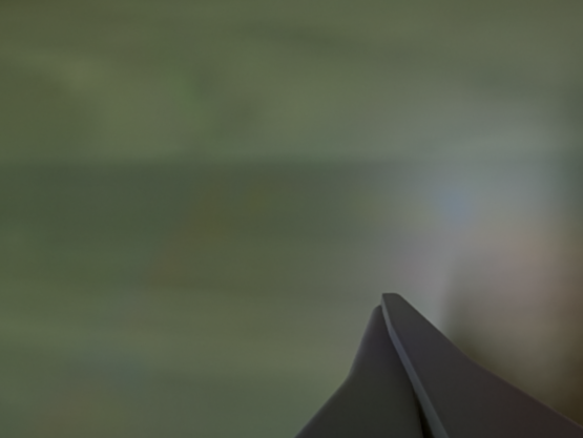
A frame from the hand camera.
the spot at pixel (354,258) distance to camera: 0.177 meters
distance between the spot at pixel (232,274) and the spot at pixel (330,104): 0.057 meters
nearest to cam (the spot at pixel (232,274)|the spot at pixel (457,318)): the spot at pixel (457,318)
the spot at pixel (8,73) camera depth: 0.233 meters
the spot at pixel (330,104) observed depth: 0.187 meters
